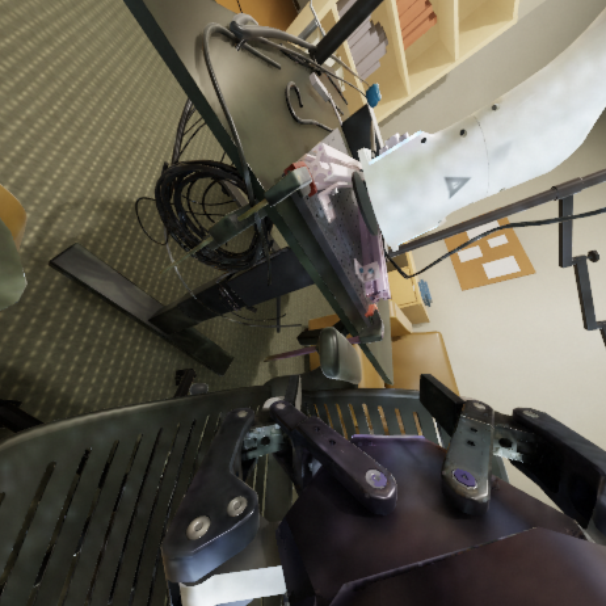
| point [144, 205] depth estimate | 0.859 m |
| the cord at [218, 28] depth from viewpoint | 0.216 m |
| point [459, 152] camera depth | 0.267 m |
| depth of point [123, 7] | 1.052 m |
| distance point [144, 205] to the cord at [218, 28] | 0.850 m |
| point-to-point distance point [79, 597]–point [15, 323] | 0.614 m |
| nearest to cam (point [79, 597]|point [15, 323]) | point [79, 597] |
